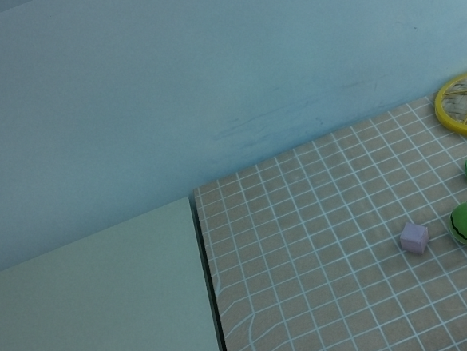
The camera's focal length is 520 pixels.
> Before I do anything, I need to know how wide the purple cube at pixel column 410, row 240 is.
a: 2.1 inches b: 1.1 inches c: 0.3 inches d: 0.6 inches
a
